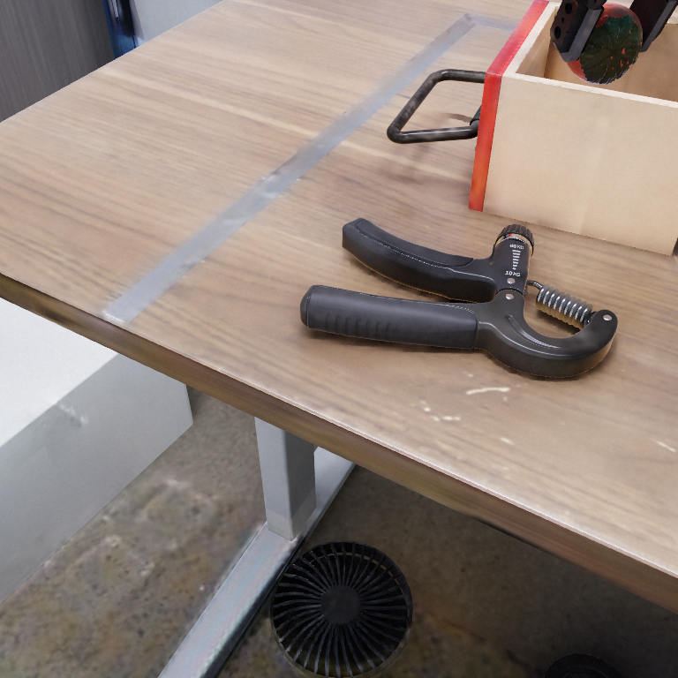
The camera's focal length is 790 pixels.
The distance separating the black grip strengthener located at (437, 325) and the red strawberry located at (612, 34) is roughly 19.6 centimeters.
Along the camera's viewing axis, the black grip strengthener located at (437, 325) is 38.7 centimeters out.
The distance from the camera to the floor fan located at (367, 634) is 110.6 centimeters.
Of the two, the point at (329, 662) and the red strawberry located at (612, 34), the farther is the point at (329, 662).
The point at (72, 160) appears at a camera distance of 53.4 centimeters.
